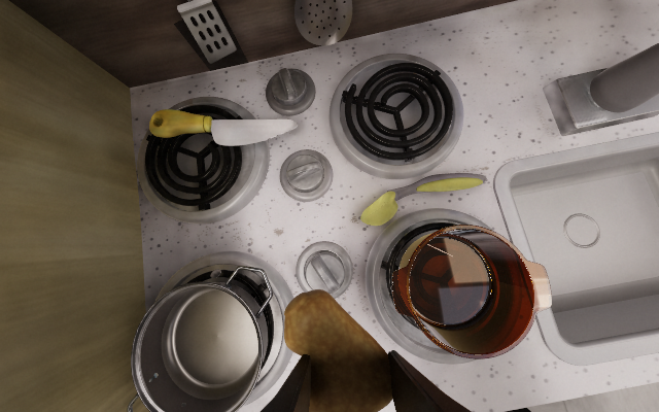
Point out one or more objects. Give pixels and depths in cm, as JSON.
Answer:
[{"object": "stove knob", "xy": [326, 275], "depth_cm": 19.2}, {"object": "hanging strainer ladle", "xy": [342, 25], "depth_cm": 21.5}, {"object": "clear brown pot", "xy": [483, 306], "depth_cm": 18.2}, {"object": "yellow handled knife", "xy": [165, 118], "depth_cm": 21.0}, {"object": "hanging slotted spatula", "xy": [192, 6], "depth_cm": 18.0}, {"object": "silver metal pot", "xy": [200, 357], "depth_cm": 18.8}]

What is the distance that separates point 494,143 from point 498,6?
0.161 m

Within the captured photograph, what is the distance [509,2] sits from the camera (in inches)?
9.76

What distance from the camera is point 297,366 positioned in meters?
0.083

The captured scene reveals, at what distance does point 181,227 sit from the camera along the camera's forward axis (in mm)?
228

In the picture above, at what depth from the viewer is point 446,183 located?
0.690ft

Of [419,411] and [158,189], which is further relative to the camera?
[158,189]

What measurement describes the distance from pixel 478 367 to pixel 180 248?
11.62 inches

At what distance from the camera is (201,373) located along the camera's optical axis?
18.7 centimetres

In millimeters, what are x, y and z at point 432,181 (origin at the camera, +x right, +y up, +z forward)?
(98, 23, 213)

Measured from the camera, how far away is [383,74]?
22.4cm

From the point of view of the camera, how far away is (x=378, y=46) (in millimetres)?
248

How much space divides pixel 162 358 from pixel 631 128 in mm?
477

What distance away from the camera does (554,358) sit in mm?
193

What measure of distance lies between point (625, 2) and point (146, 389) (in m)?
0.574

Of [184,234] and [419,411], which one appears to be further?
[184,234]

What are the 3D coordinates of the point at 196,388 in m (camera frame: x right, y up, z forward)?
(-0.109, -0.149, 0.183)

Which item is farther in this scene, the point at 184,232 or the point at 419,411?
the point at 184,232
